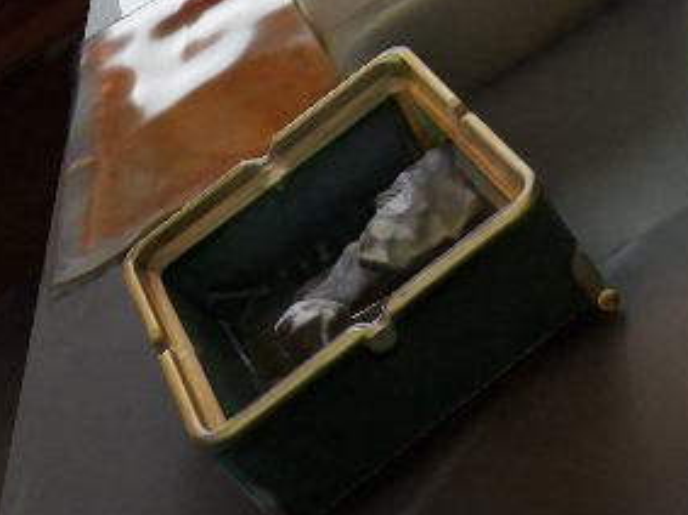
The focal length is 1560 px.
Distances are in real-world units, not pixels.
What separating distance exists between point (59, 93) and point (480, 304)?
3.239 feet

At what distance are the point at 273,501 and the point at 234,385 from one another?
5.0 cm

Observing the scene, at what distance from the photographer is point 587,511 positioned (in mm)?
385

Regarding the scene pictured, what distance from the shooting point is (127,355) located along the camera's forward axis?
0.555 metres

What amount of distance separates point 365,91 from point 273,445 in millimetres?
136

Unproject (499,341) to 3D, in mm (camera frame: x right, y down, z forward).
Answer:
(42, 23, 423)

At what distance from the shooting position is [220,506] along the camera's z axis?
0.467 m

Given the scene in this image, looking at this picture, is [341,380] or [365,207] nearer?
[341,380]

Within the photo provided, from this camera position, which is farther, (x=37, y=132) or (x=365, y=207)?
(x=37, y=132)

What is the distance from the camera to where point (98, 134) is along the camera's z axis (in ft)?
2.215

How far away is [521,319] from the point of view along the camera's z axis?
1.385ft

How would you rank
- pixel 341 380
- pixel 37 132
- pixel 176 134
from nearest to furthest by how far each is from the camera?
pixel 341 380
pixel 176 134
pixel 37 132

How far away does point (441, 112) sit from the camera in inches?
18.39

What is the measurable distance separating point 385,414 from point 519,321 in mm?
44

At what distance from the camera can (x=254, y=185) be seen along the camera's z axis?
50.1 centimetres

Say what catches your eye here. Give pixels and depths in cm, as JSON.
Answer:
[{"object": "green rectangular container", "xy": [212, 351], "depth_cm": 47.7}, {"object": "long crumpled white tissue", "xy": [436, 205], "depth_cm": 45.4}, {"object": "whitish cylinder", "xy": [458, 10], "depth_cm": 52.8}]

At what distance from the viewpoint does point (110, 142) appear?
662 millimetres

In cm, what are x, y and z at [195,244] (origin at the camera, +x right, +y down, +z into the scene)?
(-4.8, -0.4, 50.2)
